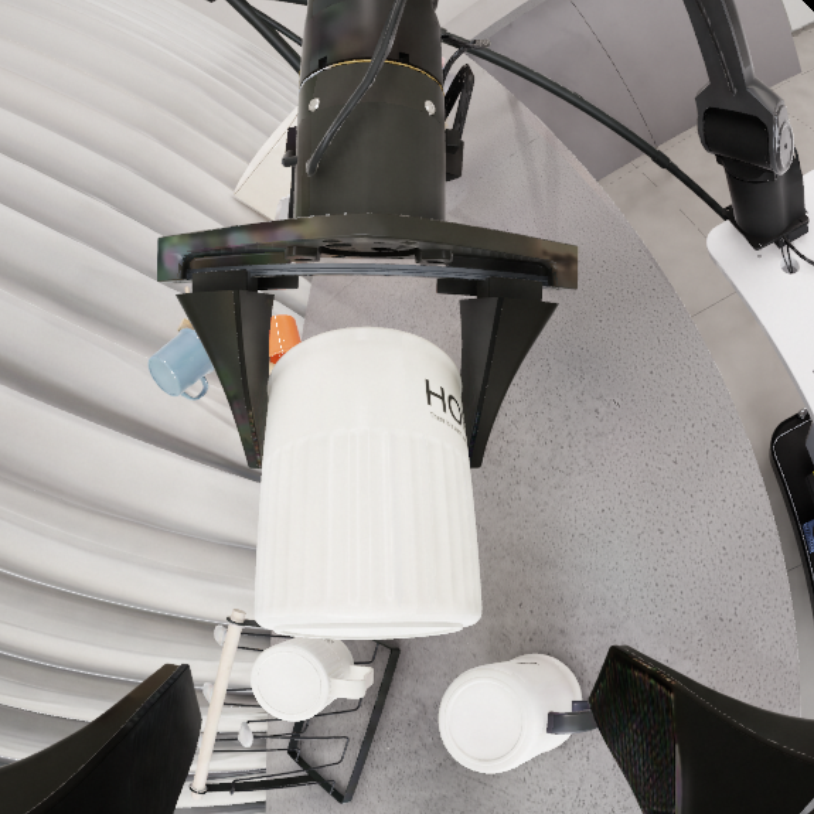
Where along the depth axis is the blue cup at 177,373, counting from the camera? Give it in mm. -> Approx. 490mm.
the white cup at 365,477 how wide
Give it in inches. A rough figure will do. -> Approx. 3in.
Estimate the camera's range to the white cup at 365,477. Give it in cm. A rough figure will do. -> Approx. 12cm.
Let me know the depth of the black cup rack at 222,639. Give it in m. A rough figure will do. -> Approx. 0.40m.
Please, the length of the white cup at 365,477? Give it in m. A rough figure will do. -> Approx. 0.10m.
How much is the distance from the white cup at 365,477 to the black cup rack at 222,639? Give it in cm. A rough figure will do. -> Approx. 40cm.
